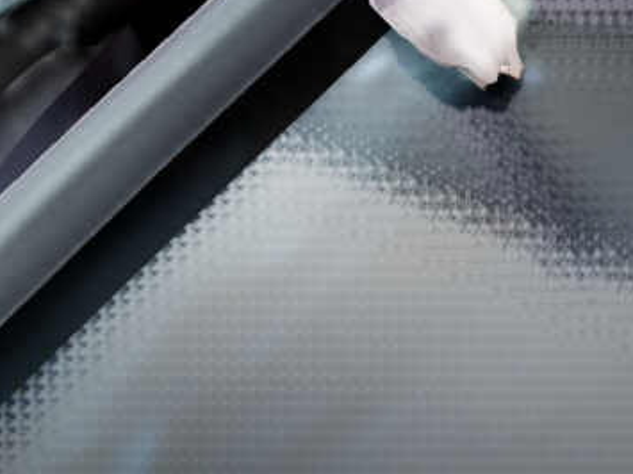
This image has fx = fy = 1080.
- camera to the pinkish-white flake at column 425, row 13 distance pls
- 16.1 centimeters
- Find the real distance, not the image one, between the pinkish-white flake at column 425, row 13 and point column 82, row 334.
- 7.1 centimeters
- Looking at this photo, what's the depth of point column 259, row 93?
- 20.1 centimeters
